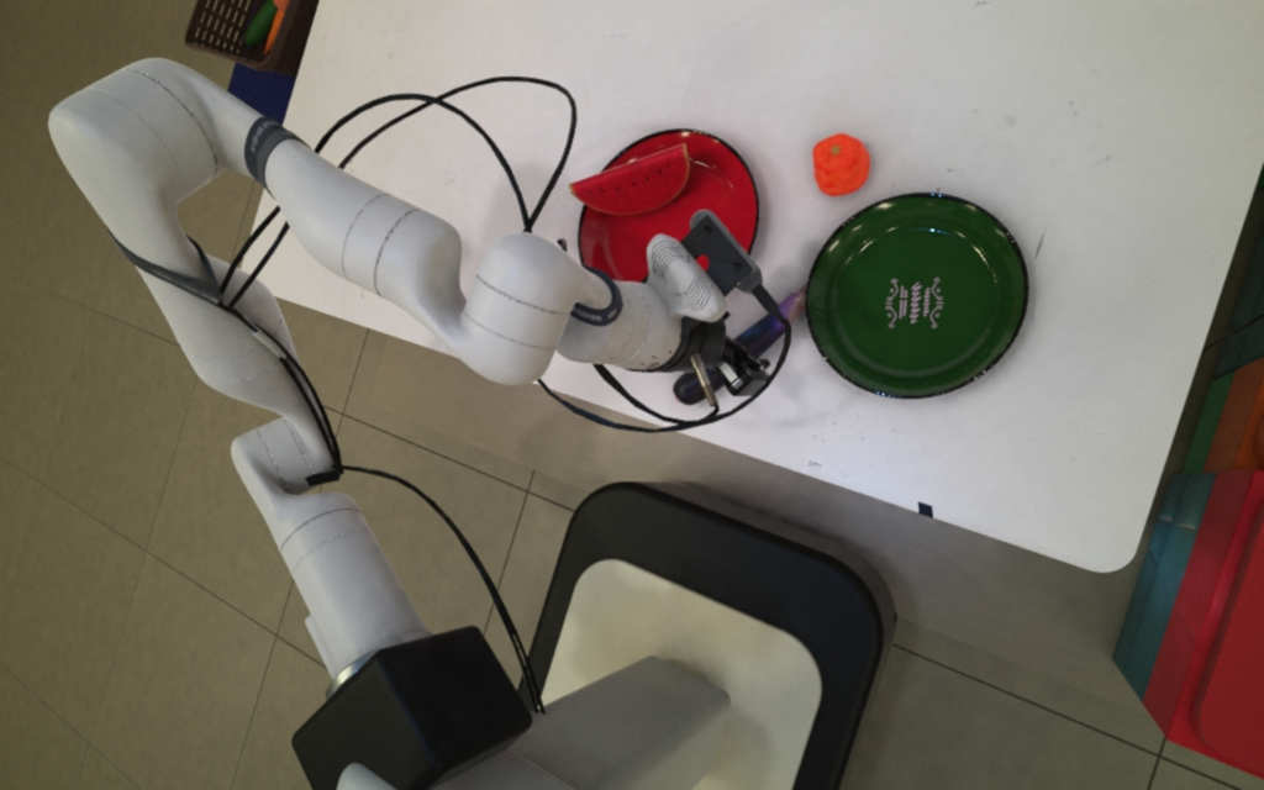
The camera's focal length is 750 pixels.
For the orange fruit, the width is 6.5 centimetres.
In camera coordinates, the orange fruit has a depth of 82.9 centimetres.
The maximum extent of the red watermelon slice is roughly 13.9 centimetres.
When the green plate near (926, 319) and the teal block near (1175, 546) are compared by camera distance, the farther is the teal block.
